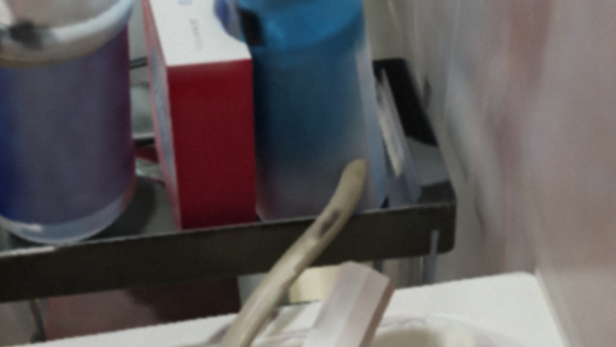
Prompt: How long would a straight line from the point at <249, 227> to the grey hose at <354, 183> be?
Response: 7.3cm

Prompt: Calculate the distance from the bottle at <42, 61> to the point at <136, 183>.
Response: 17.5cm

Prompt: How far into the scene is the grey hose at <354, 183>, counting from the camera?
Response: 64.8cm

